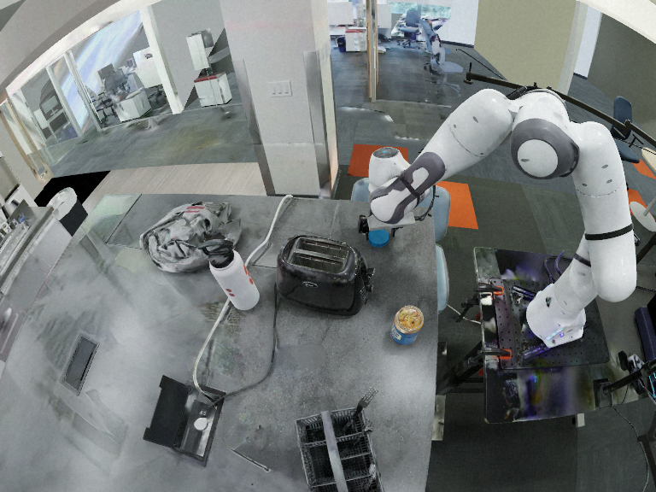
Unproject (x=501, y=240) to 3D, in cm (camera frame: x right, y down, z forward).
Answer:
(145.6, -4.6, 215.0)

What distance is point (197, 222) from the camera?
1.032 metres

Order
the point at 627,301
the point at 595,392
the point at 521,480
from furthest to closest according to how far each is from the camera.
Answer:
1. the point at 521,480
2. the point at 627,301
3. the point at 595,392

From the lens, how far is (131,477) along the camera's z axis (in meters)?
0.516

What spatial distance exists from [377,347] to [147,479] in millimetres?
787

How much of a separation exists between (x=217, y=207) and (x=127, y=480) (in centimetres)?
105.5

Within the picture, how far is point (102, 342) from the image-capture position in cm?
80.4

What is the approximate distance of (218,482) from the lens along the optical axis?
0.541 meters

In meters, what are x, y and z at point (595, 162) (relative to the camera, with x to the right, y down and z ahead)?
(0.434, -0.135, 0.318)

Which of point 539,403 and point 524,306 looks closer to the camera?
point 539,403

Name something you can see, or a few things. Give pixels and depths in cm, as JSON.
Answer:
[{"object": "black toaster", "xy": [316, 259], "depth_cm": 77.5}, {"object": "dark grey cutlery basket", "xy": [336, 462], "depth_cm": 41.4}, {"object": "white water bottle", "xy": [237, 284], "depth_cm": 76.0}, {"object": "black outlet lid", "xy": [169, 407], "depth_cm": 64.0}, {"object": "peanut butter jar", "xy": [402, 325], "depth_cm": 69.1}, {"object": "metal fork", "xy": [363, 403], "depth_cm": 55.1}]

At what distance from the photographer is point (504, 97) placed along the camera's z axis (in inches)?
15.87

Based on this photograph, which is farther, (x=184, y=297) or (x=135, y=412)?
(x=184, y=297)

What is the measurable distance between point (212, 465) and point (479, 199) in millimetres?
2763

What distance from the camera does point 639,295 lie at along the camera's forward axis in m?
0.701

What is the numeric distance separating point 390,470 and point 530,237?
236.0 centimetres

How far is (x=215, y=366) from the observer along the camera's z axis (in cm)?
75.5

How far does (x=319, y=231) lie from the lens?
3.492 ft
